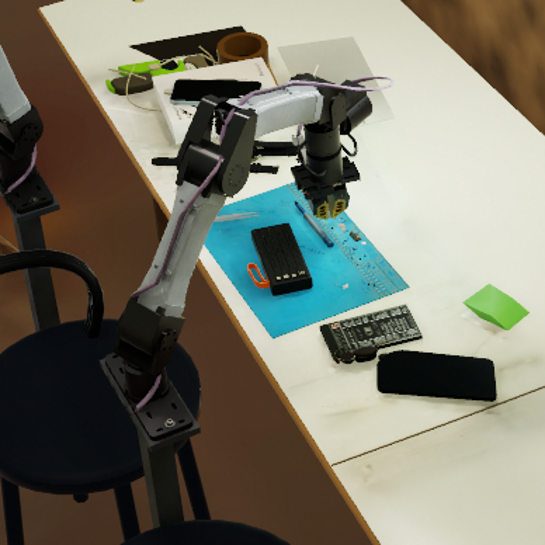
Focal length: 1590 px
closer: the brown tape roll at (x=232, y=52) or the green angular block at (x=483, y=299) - The green angular block
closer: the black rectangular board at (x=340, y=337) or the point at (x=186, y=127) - The black rectangular board at (x=340, y=337)
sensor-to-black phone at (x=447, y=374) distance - 2.40 m
